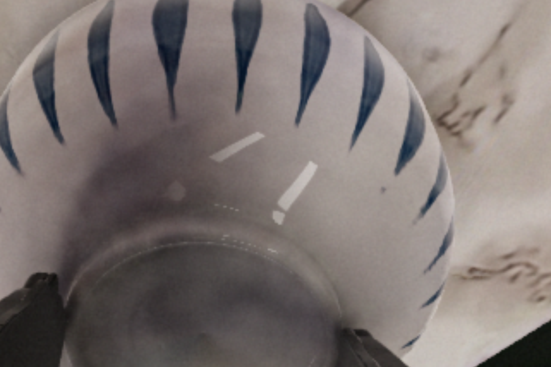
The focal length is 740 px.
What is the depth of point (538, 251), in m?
0.20
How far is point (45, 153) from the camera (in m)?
0.14
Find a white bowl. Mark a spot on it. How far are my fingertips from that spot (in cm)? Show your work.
Where the fingertips would meet: pixel (203, 303), depth ≈ 13.9 cm
White bowl: pixel (215, 285), depth ≈ 14.1 cm
Forward = object depth - fingertip depth = 14.1 - 13.9 = 0.2 cm
Right of the fingertips ≈ 0.2 cm
Down from the fingertips ≈ -0.3 cm
Straight-line distance = √(forward² + right² + down²) = √(0.2² + 0.2² + (-0.3)²) = 0.4 cm
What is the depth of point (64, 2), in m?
0.16
